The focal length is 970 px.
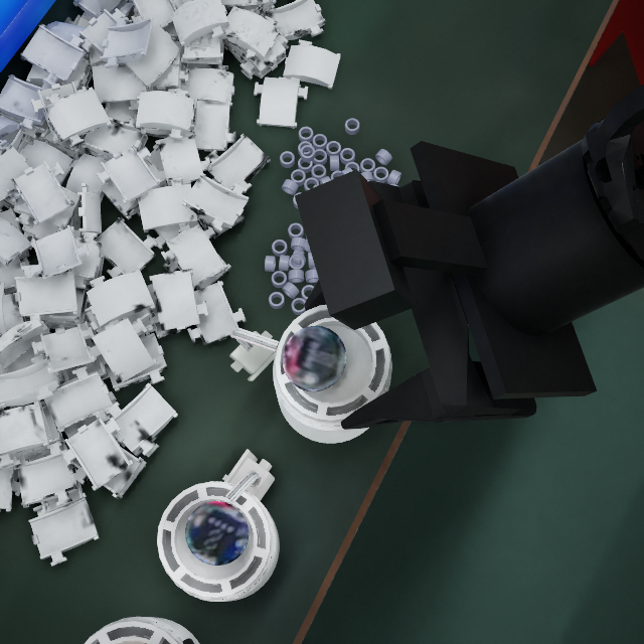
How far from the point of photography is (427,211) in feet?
1.057

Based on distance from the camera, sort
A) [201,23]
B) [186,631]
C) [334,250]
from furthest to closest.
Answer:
1. [201,23]
2. [186,631]
3. [334,250]

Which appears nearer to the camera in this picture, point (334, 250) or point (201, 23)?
point (334, 250)

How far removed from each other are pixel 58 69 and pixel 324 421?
27.0 centimetres

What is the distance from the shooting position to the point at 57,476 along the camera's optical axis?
496 mm

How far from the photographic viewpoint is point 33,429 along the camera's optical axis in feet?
1.599

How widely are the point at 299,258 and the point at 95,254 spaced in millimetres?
109

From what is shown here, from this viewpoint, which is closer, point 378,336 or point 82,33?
point 378,336

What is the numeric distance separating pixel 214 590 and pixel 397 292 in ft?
0.706

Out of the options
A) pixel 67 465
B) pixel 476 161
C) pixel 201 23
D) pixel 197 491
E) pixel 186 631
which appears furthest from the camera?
pixel 201 23

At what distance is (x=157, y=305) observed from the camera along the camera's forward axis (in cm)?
51.6

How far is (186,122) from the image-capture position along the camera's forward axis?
548 millimetres

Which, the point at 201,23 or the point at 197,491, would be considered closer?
the point at 197,491

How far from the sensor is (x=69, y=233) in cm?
51.1

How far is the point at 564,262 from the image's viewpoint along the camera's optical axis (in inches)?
13.19

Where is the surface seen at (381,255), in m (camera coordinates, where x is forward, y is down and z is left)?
(0.298, -0.020, -0.018)

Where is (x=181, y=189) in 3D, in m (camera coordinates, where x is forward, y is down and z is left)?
(0.537, -0.073, 0.077)

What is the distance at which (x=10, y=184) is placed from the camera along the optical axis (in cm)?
53.2

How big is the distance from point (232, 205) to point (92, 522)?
7.32 inches

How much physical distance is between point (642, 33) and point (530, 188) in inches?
41.91

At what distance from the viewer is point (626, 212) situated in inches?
12.10

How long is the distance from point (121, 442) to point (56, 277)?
93 mm

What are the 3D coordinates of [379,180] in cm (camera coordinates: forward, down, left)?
(55.3, -8.0, -3.3)
